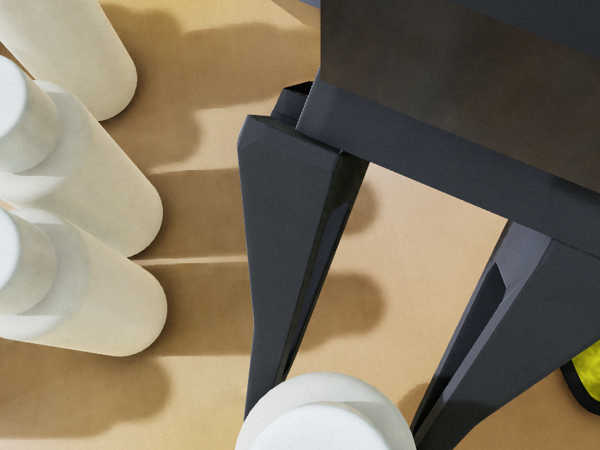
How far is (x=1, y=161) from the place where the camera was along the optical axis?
195 mm

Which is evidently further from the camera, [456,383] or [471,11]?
[456,383]

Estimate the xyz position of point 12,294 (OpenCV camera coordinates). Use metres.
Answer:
(-0.071, 0.017, 0.181)

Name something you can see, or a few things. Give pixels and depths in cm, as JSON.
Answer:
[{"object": "white bottle", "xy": [6, 291], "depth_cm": 17.8}]

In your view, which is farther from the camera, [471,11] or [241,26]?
[241,26]

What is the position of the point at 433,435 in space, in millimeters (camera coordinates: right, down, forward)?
(29, 46, 157)

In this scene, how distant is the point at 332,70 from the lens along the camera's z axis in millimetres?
81

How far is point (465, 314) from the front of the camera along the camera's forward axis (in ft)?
0.612

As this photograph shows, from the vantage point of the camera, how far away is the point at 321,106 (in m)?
0.136

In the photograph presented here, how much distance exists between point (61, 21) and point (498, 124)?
0.694 ft

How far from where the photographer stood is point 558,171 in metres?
0.080

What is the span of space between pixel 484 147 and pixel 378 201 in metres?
0.179

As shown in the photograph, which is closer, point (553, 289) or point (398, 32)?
point (398, 32)

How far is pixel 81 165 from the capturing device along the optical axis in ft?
0.705

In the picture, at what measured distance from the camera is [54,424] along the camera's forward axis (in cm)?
29.8

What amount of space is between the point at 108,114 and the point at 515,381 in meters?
0.231

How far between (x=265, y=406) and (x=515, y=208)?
6.1 centimetres

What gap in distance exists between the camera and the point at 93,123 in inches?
8.76
